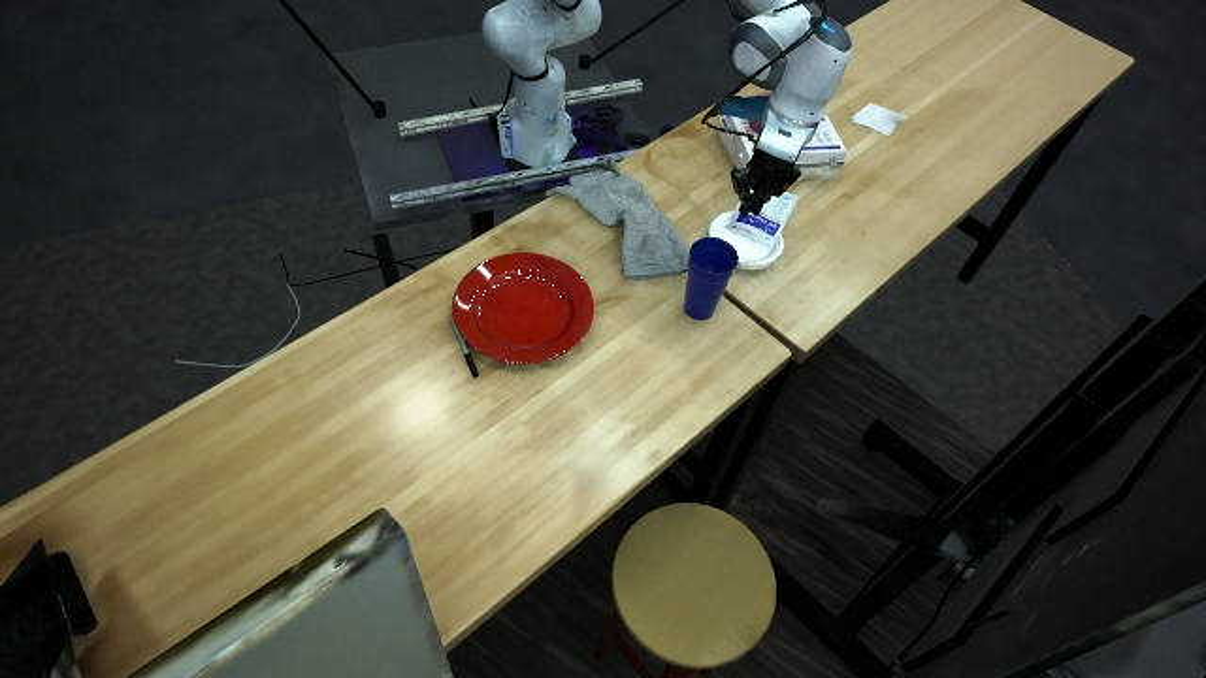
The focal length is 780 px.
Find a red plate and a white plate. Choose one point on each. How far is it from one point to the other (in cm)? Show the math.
Red plate: at (488, 317), depth ≈ 144.9 cm
White plate: at (752, 257), depth ≈ 158.2 cm
Difference across the image ≈ 52.7 cm
Depth difference = 158.2 - 144.9 = 13.3 cm
Total distance = √(difference across the image² + depth difference²) = √(52.7² + 13.3²) = 54.4 cm
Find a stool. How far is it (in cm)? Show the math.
Pixel: (713, 571)
Edges: (610, 578), (774, 610)
Apparent size = √((774 - 610)² + (610 - 578)²) = 167 px
Physical size ≈ 31.9 cm
Depth = focal length · physical size / apparent size = 780 · 31.9 / 167 = 149.0 cm
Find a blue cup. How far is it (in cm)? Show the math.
Pixel: (703, 277)
Edges: (705, 320), (716, 237)
Apparent size = √((716 - 705)² + (320 - 237)²) = 84 px
Physical size ≈ 16.0 cm
Depth = focal length · physical size / apparent size = 780 · 16.0 / 84 = 148.6 cm
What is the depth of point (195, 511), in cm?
119.0
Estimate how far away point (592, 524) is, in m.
1.239
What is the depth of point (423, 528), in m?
1.205
